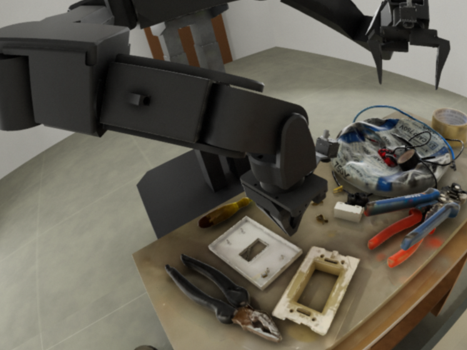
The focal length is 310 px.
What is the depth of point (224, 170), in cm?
110.2
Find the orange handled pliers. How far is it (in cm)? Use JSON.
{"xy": [404, 222], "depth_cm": 43.5}
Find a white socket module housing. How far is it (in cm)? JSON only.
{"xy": [344, 212], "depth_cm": 48.1}
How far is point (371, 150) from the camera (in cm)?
59.2
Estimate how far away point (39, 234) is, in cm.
149.2
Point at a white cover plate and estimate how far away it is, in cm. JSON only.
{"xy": [232, 238], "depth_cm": 50.4}
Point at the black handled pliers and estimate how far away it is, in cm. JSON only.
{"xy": [204, 300], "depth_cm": 40.3}
